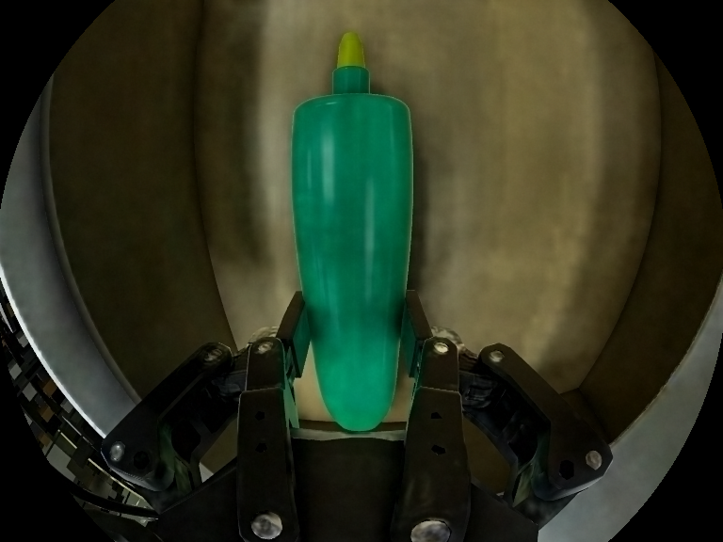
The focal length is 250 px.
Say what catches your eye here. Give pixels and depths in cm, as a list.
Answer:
- green plastic bottle (333,231): 8.5 cm

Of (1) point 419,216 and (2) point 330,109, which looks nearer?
(2) point 330,109

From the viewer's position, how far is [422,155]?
104mm

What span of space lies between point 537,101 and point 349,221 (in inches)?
4.62

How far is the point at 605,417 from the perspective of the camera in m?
0.134

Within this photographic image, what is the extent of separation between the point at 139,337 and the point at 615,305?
317mm

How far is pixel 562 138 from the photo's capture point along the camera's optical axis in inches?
3.67

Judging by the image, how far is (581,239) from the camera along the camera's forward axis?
117 mm

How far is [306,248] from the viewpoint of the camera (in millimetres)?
91

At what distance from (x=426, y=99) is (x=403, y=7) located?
2.06 inches

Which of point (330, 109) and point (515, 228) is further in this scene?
point (515, 228)

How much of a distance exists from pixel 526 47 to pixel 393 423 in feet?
0.912

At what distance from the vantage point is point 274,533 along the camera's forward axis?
0.96 inches

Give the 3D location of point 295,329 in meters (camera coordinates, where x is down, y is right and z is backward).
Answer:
(0.022, -0.024, -0.089)

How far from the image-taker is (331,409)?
13.7 centimetres

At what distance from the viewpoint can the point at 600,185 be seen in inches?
3.99

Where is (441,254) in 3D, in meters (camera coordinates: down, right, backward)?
(-0.008, 0.040, -0.124)

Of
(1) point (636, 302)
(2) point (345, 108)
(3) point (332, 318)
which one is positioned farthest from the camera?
(1) point (636, 302)
